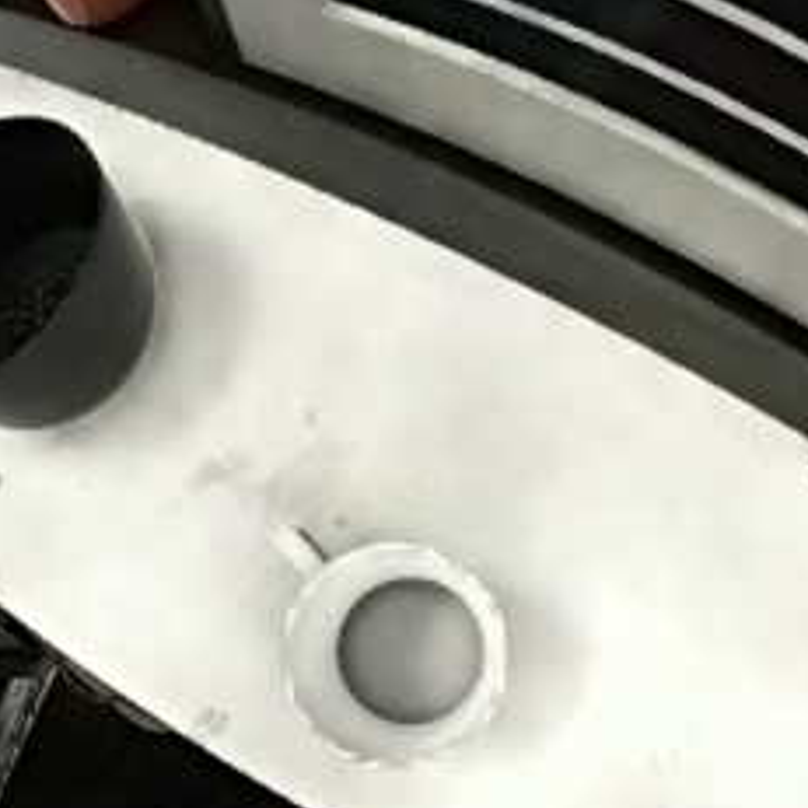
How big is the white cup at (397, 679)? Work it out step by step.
True size ~ 7.0 cm
Opposite edges: (381, 542), (408, 769)
Apparent size = sqrt((408 - 381)**2 + (769 - 542)**2) = 229 px
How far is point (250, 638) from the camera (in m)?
0.311
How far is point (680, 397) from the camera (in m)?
0.327
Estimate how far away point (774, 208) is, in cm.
20.4
